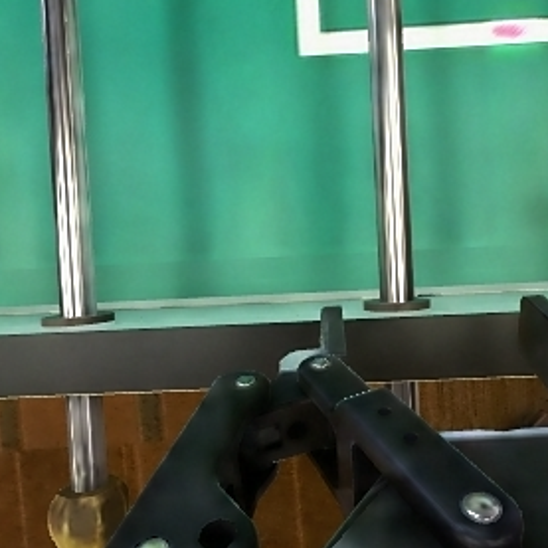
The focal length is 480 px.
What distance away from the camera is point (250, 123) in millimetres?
300

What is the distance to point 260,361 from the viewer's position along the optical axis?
0.628ft

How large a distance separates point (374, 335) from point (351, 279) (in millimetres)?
111

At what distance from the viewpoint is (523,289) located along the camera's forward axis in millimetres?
264

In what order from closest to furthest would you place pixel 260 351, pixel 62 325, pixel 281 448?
1. pixel 281 448
2. pixel 260 351
3. pixel 62 325

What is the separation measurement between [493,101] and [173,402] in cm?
96.5

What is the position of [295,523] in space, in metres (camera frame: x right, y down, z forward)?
(0.054, 0.549, 1.062)

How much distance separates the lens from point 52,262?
31.9cm

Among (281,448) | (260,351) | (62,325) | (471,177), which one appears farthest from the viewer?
(471,177)

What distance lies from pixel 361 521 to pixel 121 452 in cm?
114.5

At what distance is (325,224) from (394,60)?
0.110 m

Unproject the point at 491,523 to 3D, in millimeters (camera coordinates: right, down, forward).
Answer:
(31, 35, 65)

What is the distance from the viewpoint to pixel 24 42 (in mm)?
317

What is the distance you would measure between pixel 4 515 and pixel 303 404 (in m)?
1.298

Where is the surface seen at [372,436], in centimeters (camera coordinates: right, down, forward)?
(1.8, 3.0, 8.6)

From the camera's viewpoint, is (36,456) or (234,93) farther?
(36,456)

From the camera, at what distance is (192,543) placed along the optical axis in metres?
0.074

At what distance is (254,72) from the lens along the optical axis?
0.298 m

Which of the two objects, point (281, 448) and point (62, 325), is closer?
point (281, 448)

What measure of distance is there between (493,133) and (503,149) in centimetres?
1.1

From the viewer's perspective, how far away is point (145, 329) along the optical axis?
197 mm

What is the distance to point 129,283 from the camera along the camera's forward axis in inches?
12.31

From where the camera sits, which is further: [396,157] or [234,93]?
[234,93]
